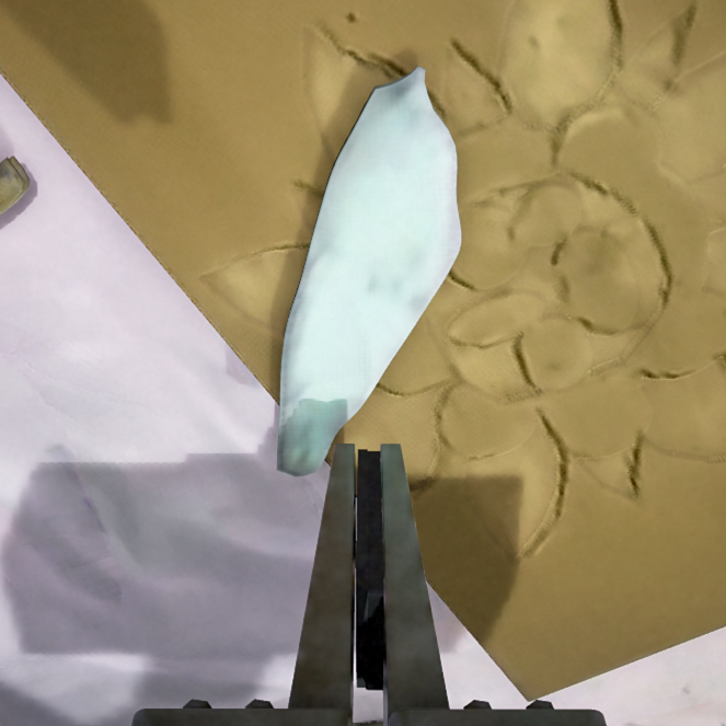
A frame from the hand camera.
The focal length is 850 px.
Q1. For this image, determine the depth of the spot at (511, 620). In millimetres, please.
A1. I'd say 302 mm.

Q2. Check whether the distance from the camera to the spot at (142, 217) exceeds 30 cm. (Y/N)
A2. N

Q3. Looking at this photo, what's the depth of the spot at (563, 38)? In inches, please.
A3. I'd say 8.3 in.

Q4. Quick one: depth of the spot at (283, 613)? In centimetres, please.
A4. It's 32.8 cm away.

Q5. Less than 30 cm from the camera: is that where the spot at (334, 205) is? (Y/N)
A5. Y

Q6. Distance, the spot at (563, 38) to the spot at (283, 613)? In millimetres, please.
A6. I'd say 228 mm.

